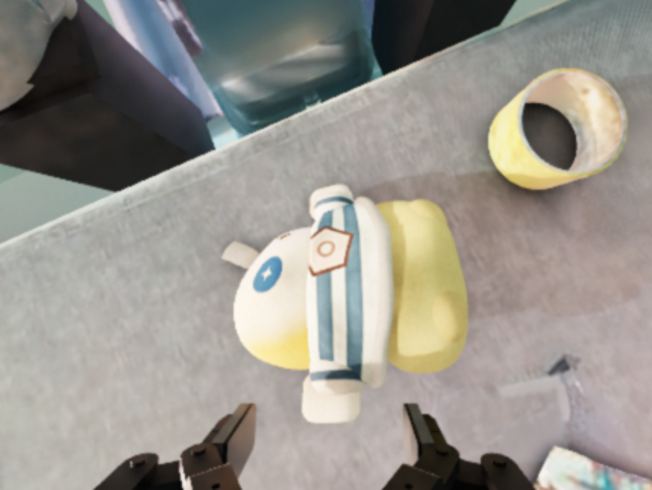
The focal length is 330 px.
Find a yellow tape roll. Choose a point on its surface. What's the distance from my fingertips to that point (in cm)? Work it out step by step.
Where the fingertips would meet: pixel (329, 420), depth ≈ 16.6 cm
Yellow tape roll: pixel (587, 100), depth ≈ 27.2 cm
Ahead = object depth − fingertip depth = 27.2 − 16.6 = 10.6 cm
Right of the fingertips ≈ 20.6 cm
Down from the fingertips ≈ -20.0 cm
Distance = √(ahead² + right² + down²) = √(10.6² + 20.6² + (-20.0)²) = 30.6 cm
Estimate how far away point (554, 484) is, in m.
0.26
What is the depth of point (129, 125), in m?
0.37
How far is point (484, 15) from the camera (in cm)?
44.6
